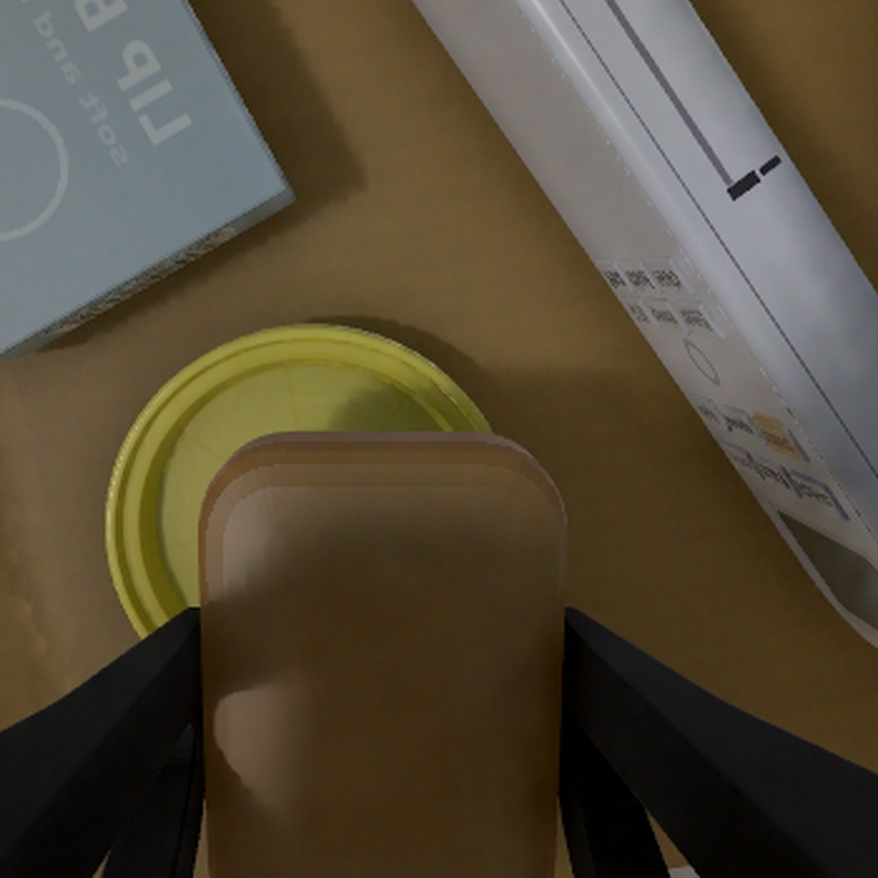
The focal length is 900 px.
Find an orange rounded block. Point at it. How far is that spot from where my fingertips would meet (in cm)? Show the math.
Where the fingertips would meet: at (380, 650), depth ~ 11.4 cm
Orange rounded block: at (354, 673), depth ~ 10.1 cm
Forward = object depth - fingertip depth = 10.1 - 11.4 = -1.3 cm
Right of the fingertips ~ -0.3 cm
Down from the fingertips ~ -0.1 cm
Straight-line distance = sqrt(forward**2 + right**2 + down**2) = sqrt((-1.3)**2 + (-0.3)**2 + (-0.1)**2) = 1.3 cm
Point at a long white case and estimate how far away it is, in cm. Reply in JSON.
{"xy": [588, 66], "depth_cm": 9.0}
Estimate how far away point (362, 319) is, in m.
0.14
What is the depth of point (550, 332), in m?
0.14
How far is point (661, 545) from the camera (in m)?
0.14
